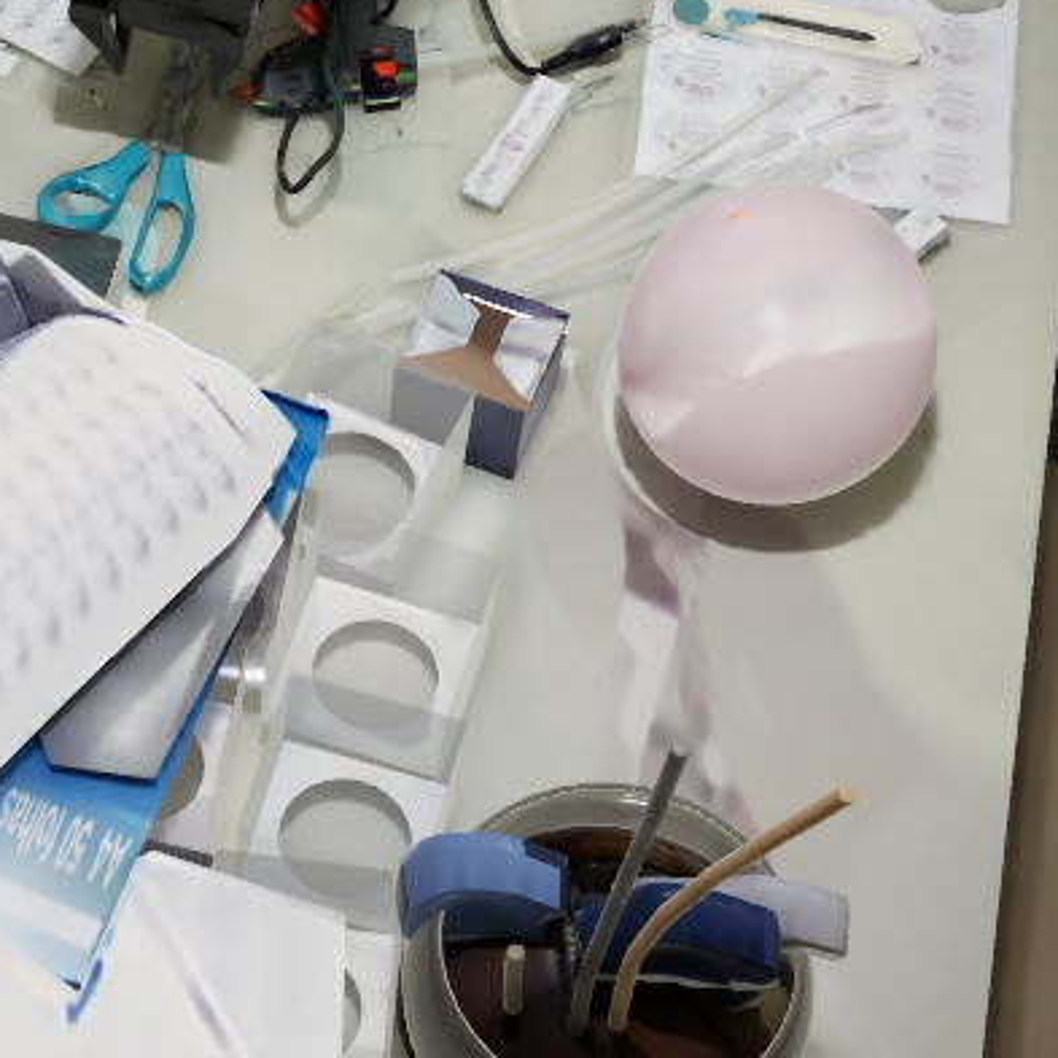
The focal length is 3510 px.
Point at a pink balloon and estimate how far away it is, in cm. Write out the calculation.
Position in the image: (741, 337)
Edges: (776, 180), (776, 502)
Span in the image = 502 - 180 = 322 px
Real span ≈ 16.6 cm
Depth = focal length * real span / span in the image = 3510 * 16.6 / 322 = 181.0 cm
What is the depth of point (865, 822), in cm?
178.2
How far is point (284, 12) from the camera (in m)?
2.072
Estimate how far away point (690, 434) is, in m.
1.786
